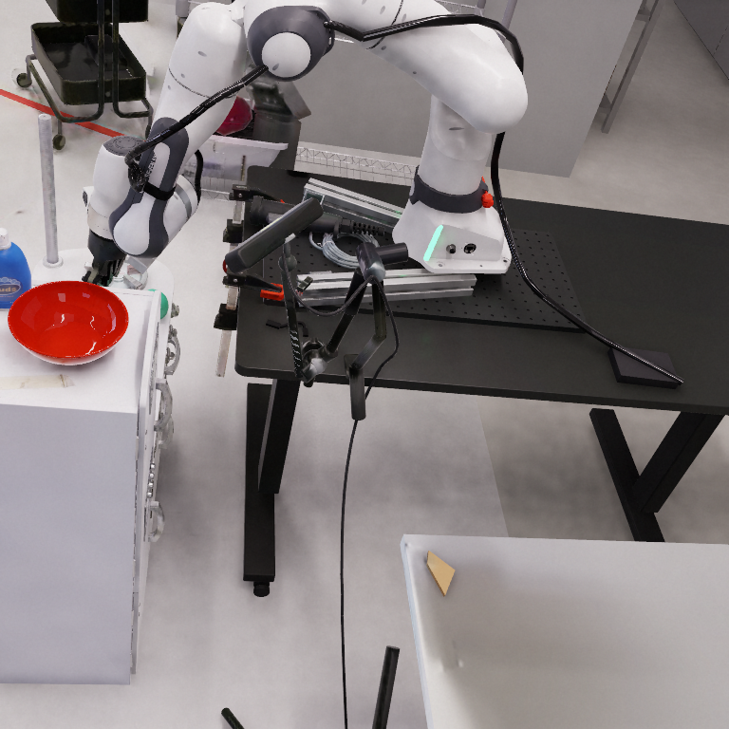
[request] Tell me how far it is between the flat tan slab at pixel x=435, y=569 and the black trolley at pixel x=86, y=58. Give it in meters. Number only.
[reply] 2.65
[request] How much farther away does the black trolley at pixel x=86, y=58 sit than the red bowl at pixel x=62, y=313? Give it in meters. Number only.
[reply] 1.90
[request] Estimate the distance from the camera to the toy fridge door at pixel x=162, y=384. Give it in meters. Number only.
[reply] 1.45
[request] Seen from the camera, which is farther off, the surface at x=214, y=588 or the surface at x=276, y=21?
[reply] surface at x=214, y=588
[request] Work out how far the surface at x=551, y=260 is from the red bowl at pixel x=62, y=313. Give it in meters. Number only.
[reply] 0.95
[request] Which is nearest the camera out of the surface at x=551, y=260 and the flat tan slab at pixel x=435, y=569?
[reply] flat tan slab at pixel x=435, y=569
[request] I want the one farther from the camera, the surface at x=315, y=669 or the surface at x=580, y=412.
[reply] surface at x=580, y=412
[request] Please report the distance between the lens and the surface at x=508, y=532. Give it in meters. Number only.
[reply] 2.20
